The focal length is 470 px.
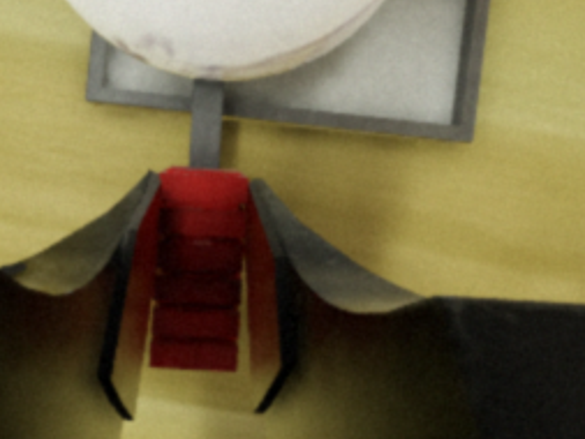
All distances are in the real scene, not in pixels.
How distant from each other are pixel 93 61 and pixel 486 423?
16.8 cm

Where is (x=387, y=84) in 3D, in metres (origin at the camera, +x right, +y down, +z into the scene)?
(0.036, -0.055, 0.193)

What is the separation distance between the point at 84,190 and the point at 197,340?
8.3 cm

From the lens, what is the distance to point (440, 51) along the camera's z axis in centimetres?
19.6

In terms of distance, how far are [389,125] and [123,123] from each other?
0.344ft

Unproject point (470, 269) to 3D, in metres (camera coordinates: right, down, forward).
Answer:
(0.072, 0.019, 0.222)

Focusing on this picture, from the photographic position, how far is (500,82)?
0.212 metres

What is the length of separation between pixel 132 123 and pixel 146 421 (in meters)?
0.125

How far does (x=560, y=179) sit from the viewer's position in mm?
224

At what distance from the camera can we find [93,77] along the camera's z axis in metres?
0.160

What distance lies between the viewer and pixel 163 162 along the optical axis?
18.6 centimetres

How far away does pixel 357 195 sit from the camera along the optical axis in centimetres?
20.6

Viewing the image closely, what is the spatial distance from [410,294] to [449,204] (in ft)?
0.489

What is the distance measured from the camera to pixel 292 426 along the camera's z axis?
0.091 metres

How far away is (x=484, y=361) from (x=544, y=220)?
0.692 feet

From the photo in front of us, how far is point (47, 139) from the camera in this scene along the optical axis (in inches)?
6.88

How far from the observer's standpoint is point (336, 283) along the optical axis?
7.9cm

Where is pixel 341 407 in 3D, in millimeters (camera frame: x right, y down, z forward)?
(5, 22, 62)
